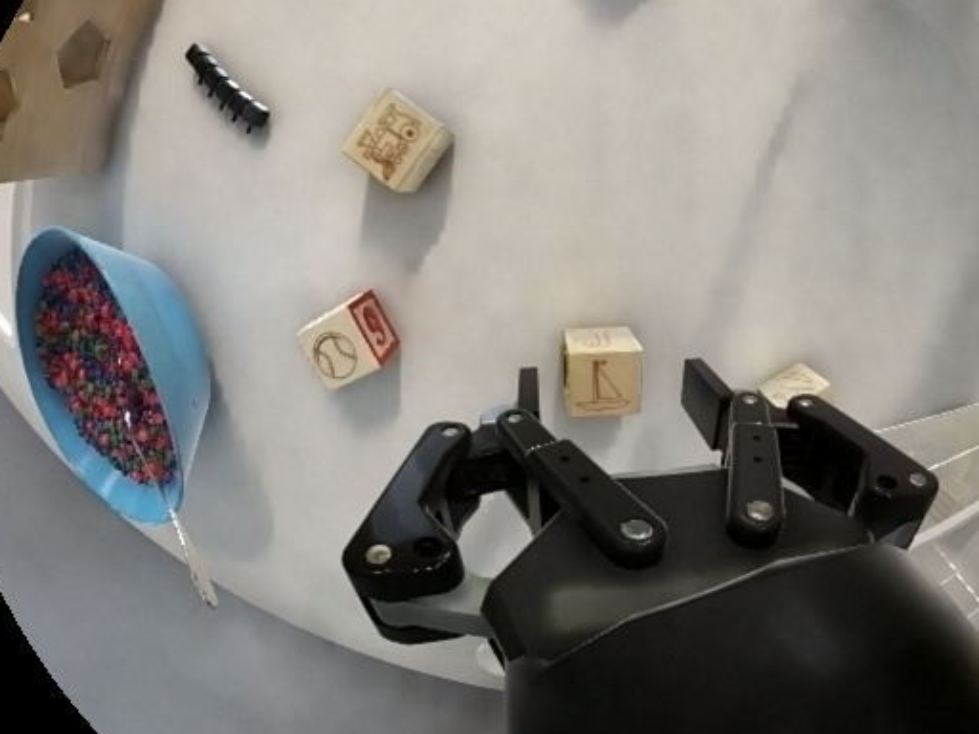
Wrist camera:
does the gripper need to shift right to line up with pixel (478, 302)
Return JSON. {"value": false}
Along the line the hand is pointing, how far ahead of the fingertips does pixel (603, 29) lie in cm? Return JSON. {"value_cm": 2.9}
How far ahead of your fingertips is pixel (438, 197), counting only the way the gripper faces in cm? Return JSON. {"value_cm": 2.8}
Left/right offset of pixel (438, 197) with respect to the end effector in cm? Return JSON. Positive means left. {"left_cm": 7.2}
